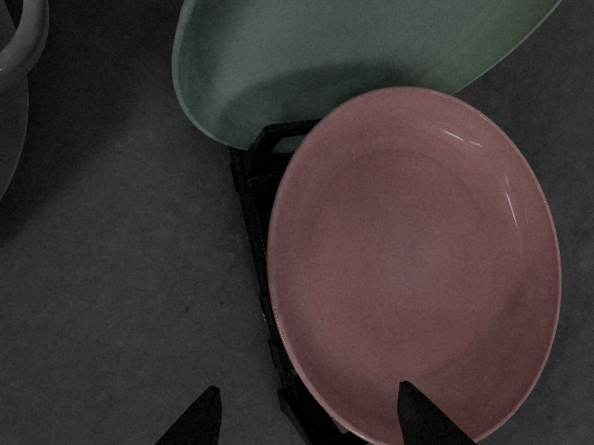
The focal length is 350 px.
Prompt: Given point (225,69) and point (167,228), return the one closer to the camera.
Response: point (225,69)

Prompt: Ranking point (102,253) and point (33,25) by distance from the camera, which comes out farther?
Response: point (102,253)

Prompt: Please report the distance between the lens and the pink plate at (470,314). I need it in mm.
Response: 225

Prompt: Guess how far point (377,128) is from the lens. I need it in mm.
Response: 213

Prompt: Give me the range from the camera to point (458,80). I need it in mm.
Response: 238

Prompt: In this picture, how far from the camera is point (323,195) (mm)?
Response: 198

